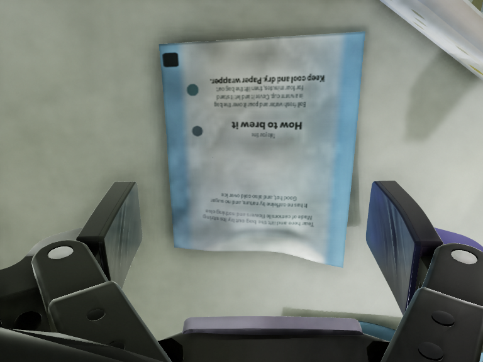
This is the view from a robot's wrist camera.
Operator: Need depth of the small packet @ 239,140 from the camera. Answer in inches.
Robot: 6.0
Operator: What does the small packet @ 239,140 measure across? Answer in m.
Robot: 0.066
